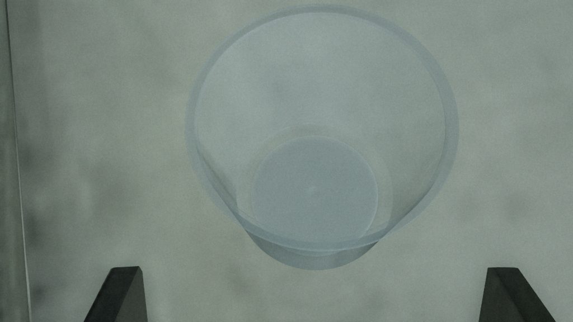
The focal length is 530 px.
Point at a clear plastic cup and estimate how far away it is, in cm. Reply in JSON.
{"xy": [291, 102], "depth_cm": 18.8}
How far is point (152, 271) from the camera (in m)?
0.185
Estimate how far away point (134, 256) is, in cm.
18.7
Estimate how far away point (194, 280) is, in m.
0.184
